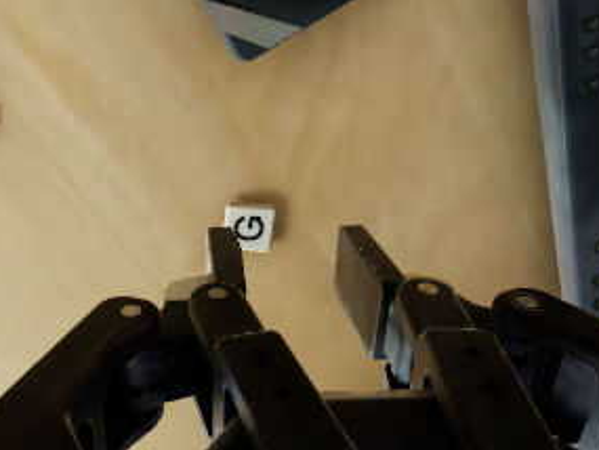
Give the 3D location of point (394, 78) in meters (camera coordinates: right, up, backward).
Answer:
(0.031, 0.051, -0.218)

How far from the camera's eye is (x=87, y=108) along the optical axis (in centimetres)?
19.8

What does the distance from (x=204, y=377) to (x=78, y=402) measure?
1.42 inches

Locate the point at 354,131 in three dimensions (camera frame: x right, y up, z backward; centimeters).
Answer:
(1.8, 3.4, -22.3)

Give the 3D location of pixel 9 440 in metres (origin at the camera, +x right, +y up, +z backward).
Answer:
(-0.042, -0.031, -0.078)

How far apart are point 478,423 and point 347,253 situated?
0.080 m

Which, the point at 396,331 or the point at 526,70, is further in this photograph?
the point at 526,70

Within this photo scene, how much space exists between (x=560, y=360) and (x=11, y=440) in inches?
4.37

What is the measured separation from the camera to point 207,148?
21.3 cm

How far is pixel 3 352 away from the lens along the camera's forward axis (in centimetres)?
23.0

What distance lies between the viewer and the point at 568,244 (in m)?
0.236

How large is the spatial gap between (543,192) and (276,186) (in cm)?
10.4

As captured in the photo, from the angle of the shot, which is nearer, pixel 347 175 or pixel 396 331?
pixel 396 331

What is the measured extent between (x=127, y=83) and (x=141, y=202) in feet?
0.147

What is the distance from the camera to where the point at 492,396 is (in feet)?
0.305

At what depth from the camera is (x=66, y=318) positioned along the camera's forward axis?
0.753ft

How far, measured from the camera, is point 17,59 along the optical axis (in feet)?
0.612

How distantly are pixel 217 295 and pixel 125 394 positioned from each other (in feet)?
0.091

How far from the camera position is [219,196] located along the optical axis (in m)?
0.222

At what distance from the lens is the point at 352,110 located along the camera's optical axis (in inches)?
8.63
